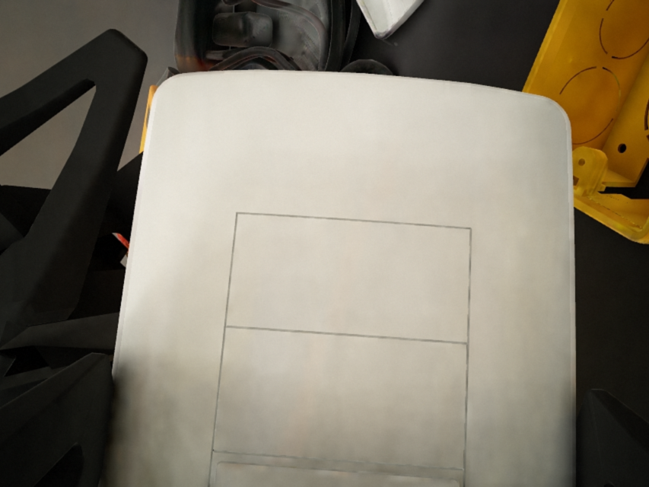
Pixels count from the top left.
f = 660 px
[INFO] camera-to-spot at (16, 189) distance: 240 millimetres
[INFO] the spot at (268, 37) ↔ the spot at (126, 477) distance: 393 millimetres
[INFO] the spot at (76, 74) range from camera: 187 millimetres
[INFO] the spot at (126, 477) distance from viewpoint: 110 millimetres
[INFO] the spot at (104, 173) depth from viewpoint: 184 millimetres
[INFO] the spot at (600, 414) distance from lens: 102 millimetres
